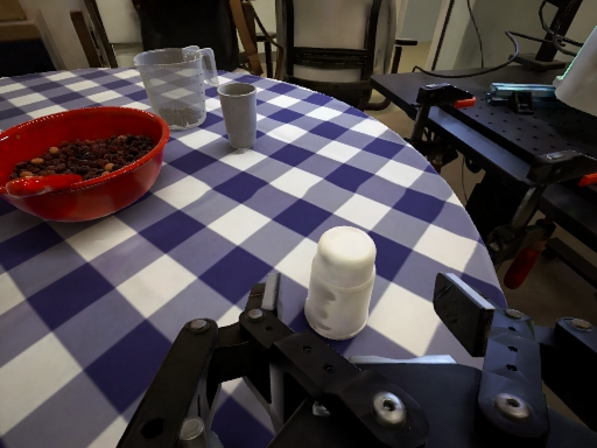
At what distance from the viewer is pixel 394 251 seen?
26.6 cm

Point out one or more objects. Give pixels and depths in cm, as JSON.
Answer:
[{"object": "grey cup", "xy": [245, 106], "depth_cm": 35.1}, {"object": "red bowl", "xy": [114, 197], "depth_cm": 26.7}, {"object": "red-handled utensil", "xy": [35, 187], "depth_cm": 18.3}, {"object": "clear plastic measuring jug", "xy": [178, 98], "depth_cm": 39.8}]

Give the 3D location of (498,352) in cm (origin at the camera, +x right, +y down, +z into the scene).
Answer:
(5.5, 3.5, 8.5)

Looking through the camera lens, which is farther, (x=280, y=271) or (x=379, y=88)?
(x=379, y=88)

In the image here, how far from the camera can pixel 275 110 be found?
19.25 inches

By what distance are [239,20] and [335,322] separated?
113.7 cm

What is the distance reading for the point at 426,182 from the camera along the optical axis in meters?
0.345

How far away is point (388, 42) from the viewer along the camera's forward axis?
3.998 feet

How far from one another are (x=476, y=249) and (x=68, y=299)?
324 millimetres

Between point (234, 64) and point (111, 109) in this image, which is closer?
point (111, 109)

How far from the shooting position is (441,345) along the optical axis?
20.4 cm

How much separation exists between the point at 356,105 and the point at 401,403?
1.477 metres

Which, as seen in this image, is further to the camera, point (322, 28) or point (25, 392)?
point (322, 28)

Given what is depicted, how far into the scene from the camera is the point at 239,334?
0.109 m

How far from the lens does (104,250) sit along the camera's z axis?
262mm

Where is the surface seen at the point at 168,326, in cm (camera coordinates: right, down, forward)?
(-8.8, 6.9, 21.1)

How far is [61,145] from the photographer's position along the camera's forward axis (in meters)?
0.334

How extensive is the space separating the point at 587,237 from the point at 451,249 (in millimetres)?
131
